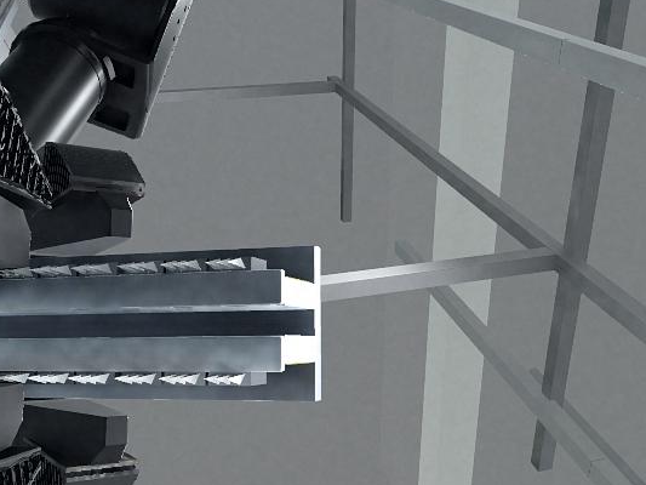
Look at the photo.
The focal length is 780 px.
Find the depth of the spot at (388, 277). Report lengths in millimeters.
1564 mm, roughly.
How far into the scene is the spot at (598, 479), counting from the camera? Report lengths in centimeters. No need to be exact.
The camera is 162 cm from the spot at (598, 479).
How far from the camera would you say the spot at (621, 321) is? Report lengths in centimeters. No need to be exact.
Its depth is about 146 cm.
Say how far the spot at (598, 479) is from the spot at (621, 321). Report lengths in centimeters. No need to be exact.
Close to 38 cm.
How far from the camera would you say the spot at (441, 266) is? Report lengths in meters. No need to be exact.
Looks like 1.60 m.
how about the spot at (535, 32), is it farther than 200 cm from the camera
no
